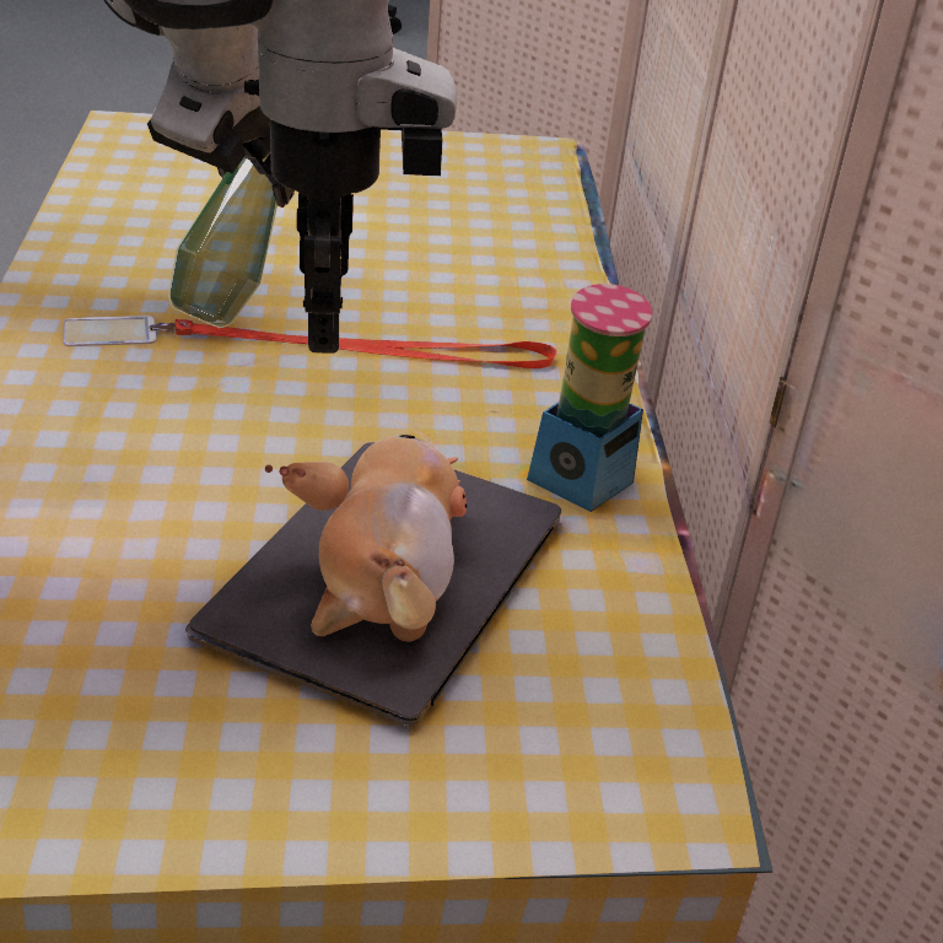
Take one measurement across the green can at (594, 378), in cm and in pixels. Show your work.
True size ≈ 6.4 cm
Endpoints: (563, 373), (633, 385)
Size in the image = √((633 − 563)² + (385 − 373)²) = 71 px
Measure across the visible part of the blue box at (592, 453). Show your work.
True size ≈ 10.4 cm
Endpoints: (536, 440), (635, 463)
Size in the image = √((635 − 536)² + (463 − 440)²) = 102 px
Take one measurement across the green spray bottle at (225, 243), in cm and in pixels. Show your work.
True size ≈ 8.7 cm
Endpoints: (193, 222), (263, 268)
Size in the image = √((263 − 193)² + (268 − 222)²) = 84 px
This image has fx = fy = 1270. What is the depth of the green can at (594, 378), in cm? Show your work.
Depth = focal length × true size ÷ size in the image = 1270 × 6.4 ÷ 71 = 114.5 cm
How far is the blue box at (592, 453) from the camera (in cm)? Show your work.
Depth = focal length × true size ÷ size in the image = 1270 × 10.4 ÷ 102 = 129.5 cm
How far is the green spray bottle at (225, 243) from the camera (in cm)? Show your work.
Depth = focal length × true size ÷ size in the image = 1270 × 8.7 ÷ 84 = 131.5 cm
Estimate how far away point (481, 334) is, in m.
1.463
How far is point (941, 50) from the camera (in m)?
0.989
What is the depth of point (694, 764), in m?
0.963
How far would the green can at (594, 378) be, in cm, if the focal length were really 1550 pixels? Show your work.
Depth = focal length × true size ÷ size in the image = 1550 × 6.4 ÷ 71 = 139.7 cm
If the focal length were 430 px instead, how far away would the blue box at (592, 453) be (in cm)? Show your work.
Depth = focal length × true size ÷ size in the image = 430 × 10.4 ÷ 102 = 43.8 cm
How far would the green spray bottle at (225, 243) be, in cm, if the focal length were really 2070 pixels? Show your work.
Depth = focal length × true size ÷ size in the image = 2070 × 8.7 ÷ 84 = 214.4 cm
